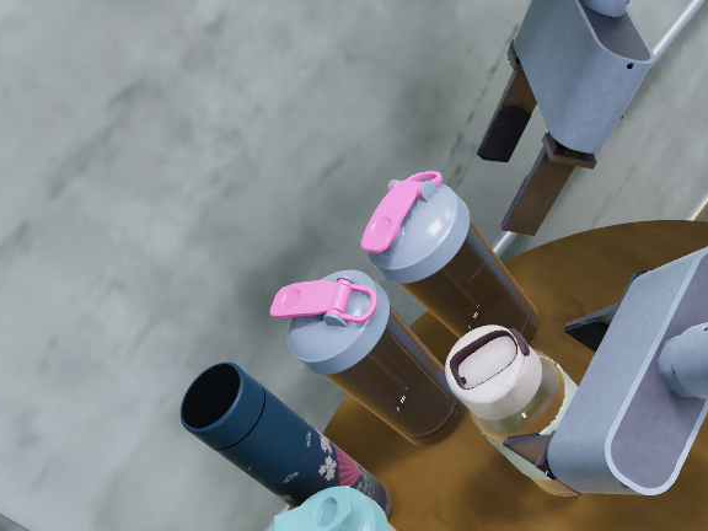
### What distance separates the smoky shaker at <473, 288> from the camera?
~39.5 inches

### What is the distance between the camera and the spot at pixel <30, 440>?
~49.7 inches

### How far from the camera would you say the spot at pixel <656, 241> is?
~41.6 inches

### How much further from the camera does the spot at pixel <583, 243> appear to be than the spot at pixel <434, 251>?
~5.9 inches

